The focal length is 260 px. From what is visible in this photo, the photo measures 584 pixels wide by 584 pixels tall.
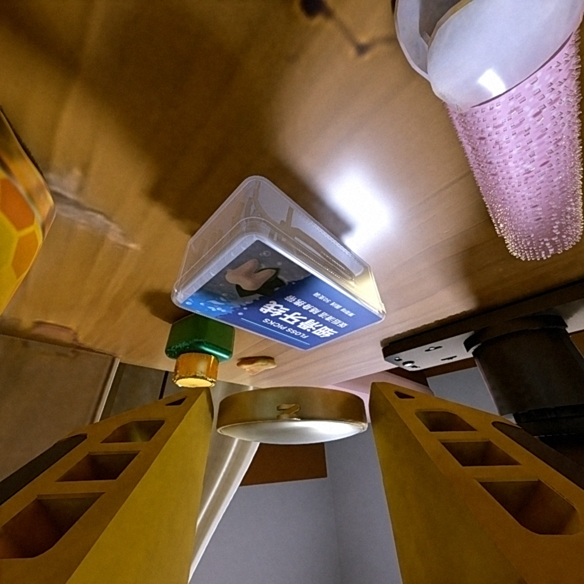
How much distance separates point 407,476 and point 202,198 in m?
0.116

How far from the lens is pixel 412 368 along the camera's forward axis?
0.922ft

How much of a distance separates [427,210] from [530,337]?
140mm

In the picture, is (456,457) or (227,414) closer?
(456,457)

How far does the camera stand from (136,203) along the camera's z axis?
0.361 ft

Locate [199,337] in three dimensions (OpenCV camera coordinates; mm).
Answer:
(-62, 31, 175)

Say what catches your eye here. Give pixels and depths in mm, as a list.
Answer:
- small golden-brown scrap [252, 363]: 269 mm
- pink hair roller [486, 53]: 51 mm
- round gold tin [343, 413]: 78 mm

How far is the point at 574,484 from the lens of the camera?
1.68 inches

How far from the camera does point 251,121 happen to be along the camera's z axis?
0.085 m

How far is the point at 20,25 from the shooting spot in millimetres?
65

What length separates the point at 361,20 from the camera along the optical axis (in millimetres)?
67

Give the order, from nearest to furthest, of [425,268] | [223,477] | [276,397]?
[276,397]
[425,268]
[223,477]

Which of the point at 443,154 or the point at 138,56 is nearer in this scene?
the point at 138,56

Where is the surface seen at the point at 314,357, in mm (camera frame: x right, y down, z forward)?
(24, 71, 279)

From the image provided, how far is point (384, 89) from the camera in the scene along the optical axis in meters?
0.080

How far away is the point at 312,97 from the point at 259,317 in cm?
8.8

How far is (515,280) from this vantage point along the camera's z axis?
0.170 meters

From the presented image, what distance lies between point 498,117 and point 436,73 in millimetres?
20
